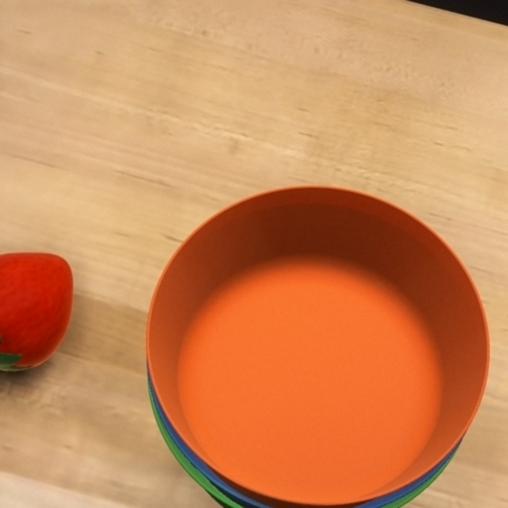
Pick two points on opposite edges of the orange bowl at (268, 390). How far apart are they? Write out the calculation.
True size ≈ 12.0 cm
Edges: (198, 226), (437, 465)
Apparent size = √((437 - 198)² + (465 - 226)²) = 338 px
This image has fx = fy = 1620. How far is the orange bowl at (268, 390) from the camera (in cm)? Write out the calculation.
Distance from the camera = focal length · true size / apparent size = 1620 · 12.0 / 338 = 57.5 cm
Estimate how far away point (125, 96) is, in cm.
69.4
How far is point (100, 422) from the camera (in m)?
0.631
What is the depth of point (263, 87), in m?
0.699
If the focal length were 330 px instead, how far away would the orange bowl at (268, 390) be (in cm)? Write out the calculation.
Distance from the camera = focal length · true size / apparent size = 330 · 12.0 / 338 = 11.7 cm
